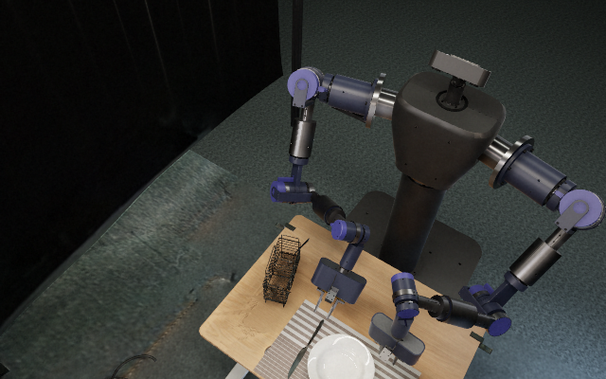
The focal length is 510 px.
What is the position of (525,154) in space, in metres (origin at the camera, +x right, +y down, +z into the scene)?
(0.610, -0.095, 1.392)

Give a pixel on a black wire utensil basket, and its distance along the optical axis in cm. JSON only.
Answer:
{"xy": [265, 280], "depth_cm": 170.3}

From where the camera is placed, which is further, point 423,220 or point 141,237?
point 141,237

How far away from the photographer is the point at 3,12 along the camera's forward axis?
5.675 feet

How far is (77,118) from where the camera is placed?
2236 millimetres

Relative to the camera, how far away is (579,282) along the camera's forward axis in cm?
254.8

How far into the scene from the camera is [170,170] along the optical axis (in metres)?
2.933

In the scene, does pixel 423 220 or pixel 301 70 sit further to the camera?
pixel 423 220

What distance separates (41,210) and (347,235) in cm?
148.6

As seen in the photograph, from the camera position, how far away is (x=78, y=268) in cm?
251.5

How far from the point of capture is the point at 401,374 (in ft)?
5.290

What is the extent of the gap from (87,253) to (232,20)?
148.3 centimetres

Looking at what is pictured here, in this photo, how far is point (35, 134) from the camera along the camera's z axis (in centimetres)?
204.3

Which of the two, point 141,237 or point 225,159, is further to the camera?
point 225,159

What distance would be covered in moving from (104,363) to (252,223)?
0.970 meters

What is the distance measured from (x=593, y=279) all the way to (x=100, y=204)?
2.512 m

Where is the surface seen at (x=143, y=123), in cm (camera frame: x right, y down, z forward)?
(-82.3, -34.0, 261.7)

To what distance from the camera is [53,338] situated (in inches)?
90.14
